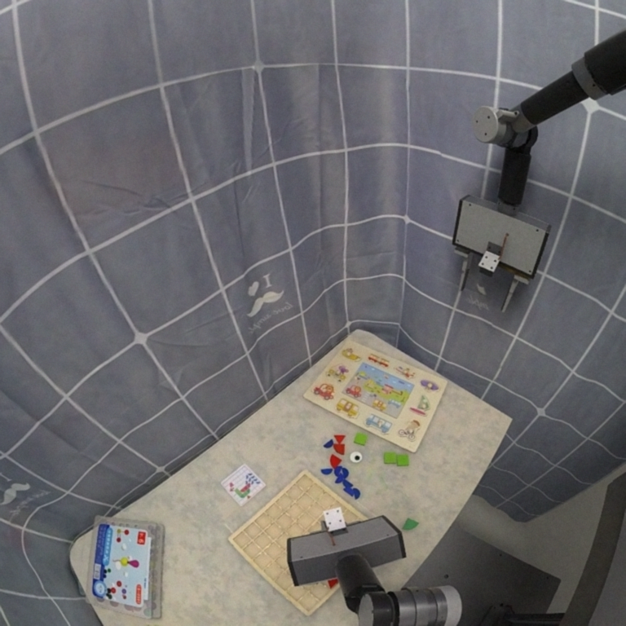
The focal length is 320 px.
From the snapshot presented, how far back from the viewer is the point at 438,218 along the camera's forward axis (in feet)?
1.86

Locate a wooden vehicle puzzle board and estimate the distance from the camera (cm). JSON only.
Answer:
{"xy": [393, 393], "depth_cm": 72.9}

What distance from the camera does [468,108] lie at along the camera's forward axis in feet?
1.31

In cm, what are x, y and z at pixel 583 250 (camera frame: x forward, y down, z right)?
(39.3, -10.5, 45.6)

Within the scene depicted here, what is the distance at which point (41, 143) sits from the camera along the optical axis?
0.21 metres

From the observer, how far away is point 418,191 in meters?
0.58

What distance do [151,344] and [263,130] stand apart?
0.37m

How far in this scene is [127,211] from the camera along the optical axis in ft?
1.08

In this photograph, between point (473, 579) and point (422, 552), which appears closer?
point (422, 552)

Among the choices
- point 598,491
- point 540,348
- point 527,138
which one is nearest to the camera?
point 527,138

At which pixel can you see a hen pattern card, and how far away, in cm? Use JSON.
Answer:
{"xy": [248, 482], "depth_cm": 58.6}

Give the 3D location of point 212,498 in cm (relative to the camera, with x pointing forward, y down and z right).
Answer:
(55.9, 38.4, -20.9)

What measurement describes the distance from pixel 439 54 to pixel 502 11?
0.465 feet

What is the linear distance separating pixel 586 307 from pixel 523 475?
2.004ft

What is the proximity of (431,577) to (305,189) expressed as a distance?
104.8 centimetres

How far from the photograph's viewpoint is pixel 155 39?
0.782 ft

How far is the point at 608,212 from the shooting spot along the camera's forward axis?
32.7 centimetres

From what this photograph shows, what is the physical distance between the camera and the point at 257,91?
1.242 ft

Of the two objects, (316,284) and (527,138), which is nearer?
(527,138)
